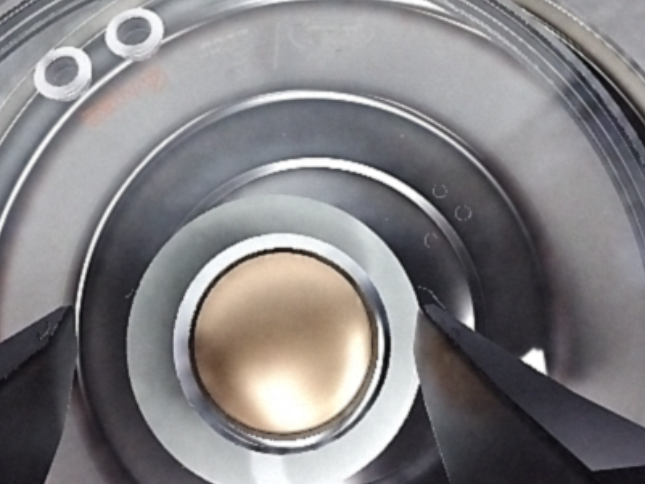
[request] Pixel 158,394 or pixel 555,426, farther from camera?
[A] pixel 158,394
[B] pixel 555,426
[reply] [A] pixel 158,394
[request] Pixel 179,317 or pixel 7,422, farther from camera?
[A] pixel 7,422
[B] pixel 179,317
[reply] [B] pixel 179,317
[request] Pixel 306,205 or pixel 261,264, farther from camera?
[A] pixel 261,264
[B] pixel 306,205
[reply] [B] pixel 306,205
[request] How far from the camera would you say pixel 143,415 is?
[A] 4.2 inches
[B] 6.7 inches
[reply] [B] 6.7 inches
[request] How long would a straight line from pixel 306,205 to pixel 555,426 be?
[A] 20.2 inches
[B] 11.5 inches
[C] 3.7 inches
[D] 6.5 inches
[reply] [C] 3.7 inches
